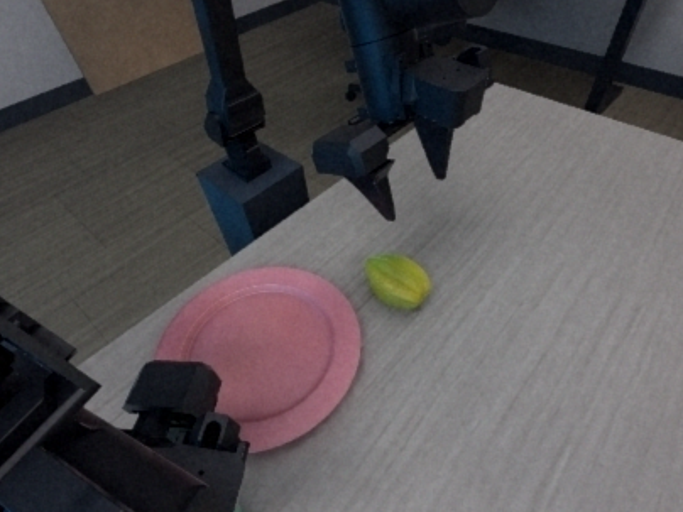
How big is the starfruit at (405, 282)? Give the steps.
True span ≈ 7.7 cm
Endpoints: (368, 282), (428, 282)
Apparent span = 428 - 368 = 60 px
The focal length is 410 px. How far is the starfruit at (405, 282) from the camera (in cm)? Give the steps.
Depth = focal length × true span / apparent span = 410 × 7.7 / 60 = 52.6 cm
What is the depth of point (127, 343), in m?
0.52
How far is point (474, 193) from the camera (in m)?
0.68
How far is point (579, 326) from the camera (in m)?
0.51
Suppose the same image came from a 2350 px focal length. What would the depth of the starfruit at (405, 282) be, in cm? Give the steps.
Depth = focal length × true span / apparent span = 2350 × 7.7 / 60 = 301.6 cm
